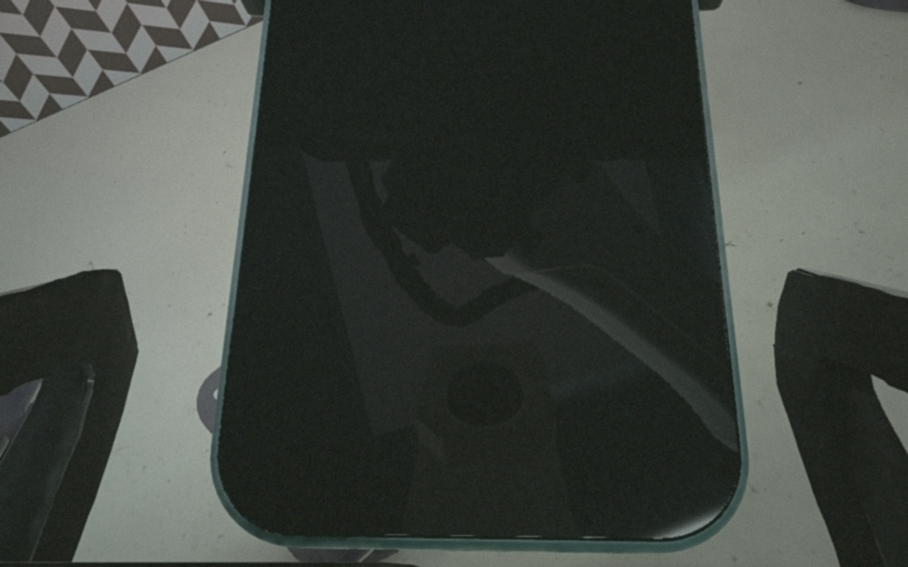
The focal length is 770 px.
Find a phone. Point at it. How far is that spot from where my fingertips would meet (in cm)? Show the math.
Where the fingertips would meet: at (458, 311), depth ≈ 11.1 cm
Phone: at (476, 231), depth ≈ 11.2 cm
Forward = object depth − fingertip depth = 11.2 − 11.1 = 0.1 cm
Right of the fingertips ≈ 0.3 cm
Down from the fingertips ≈ -1.2 cm
Straight-line distance = √(forward² + right² + down²) = √(0.1² + 0.3² + (-1.2)²) = 1.2 cm
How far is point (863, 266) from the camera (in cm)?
31.6
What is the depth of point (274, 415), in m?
0.10
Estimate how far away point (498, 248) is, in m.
0.11
